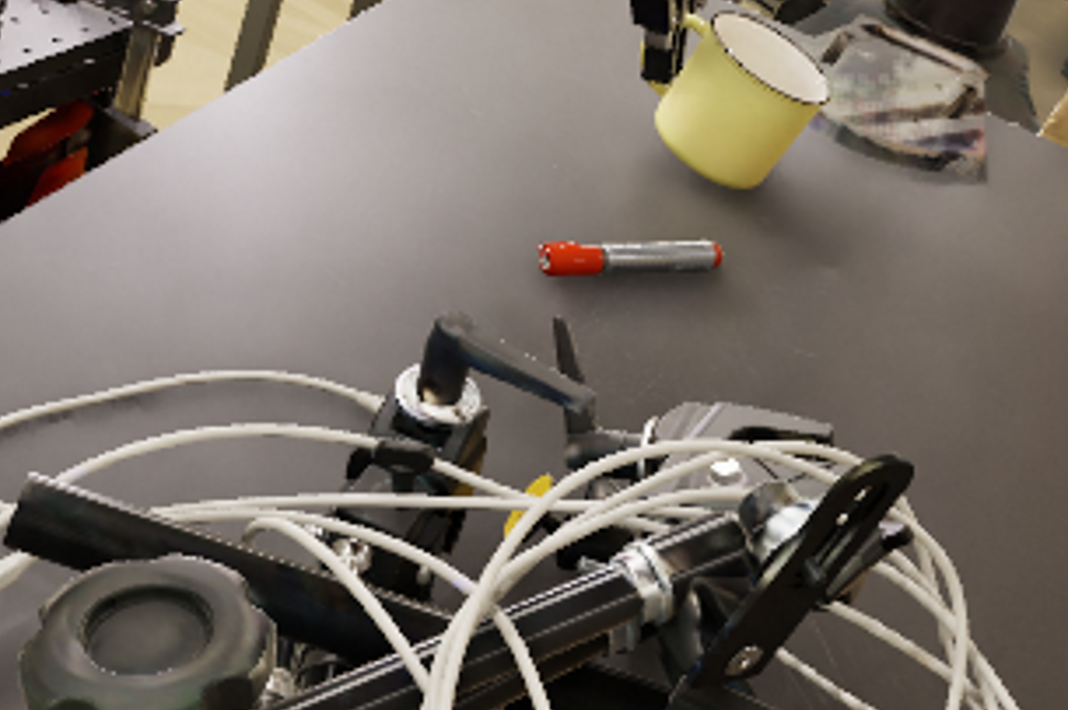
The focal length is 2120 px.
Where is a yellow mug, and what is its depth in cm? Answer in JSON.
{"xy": [716, 92], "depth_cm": 138.1}
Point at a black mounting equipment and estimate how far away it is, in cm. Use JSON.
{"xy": [425, 403], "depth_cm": 85.4}
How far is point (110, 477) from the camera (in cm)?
91.2
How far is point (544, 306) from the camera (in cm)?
118.7
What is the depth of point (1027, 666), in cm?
103.3
